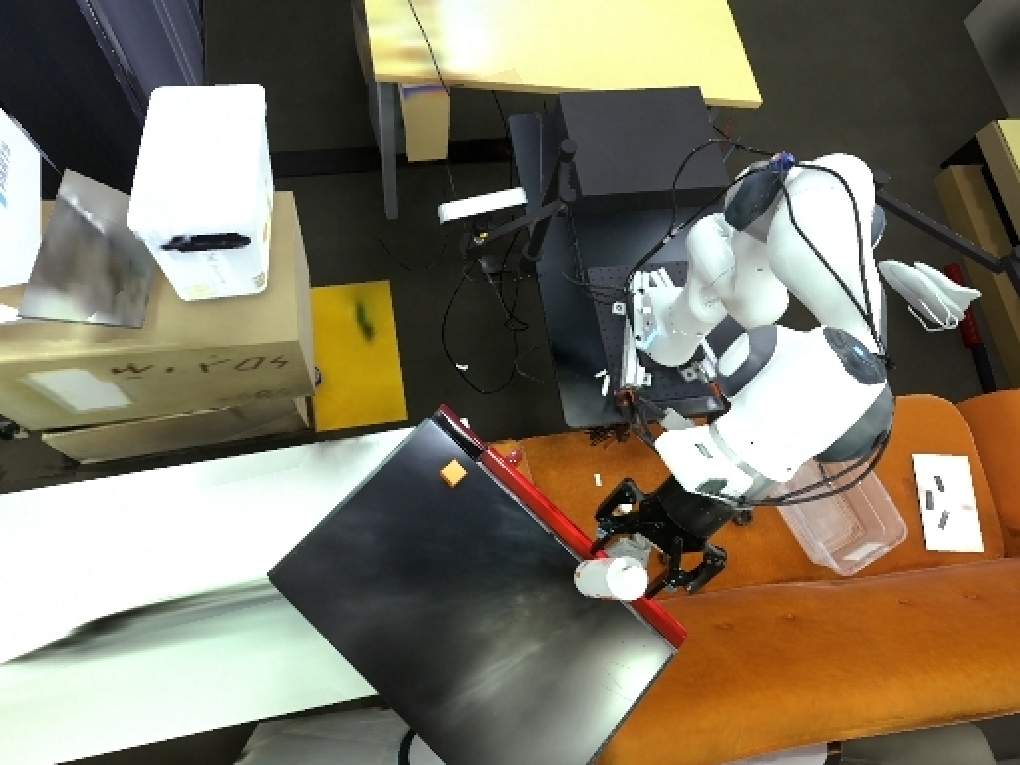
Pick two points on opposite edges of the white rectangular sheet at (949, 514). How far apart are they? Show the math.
True size ≈ 29.9 cm
Edges: (940, 456), (955, 551)
Apparent size = √((955 - 940)² + (551 - 456)²) = 96 px
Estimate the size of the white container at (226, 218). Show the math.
True size ≈ 48.1 cm
Edges: (200, 85), (200, 298)
Apparent size = 298 - 85 = 213 px
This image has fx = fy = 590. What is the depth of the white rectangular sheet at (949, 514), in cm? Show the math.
Depth = focal length · true size / apparent size = 590 · 29.9 / 96 = 183.8 cm
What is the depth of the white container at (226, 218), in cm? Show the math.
Depth = focal length · true size / apparent size = 590 · 48.1 / 213 = 133.2 cm
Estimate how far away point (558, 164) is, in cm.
129.5
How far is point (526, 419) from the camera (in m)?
2.300
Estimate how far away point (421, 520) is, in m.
0.814
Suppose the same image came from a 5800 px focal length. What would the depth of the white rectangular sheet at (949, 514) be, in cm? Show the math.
Depth = focal length · true size / apparent size = 5800 · 29.9 / 96 = 1806.5 cm
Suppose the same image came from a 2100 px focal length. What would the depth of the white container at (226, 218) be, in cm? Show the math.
Depth = focal length · true size / apparent size = 2100 · 48.1 / 213 = 474.2 cm
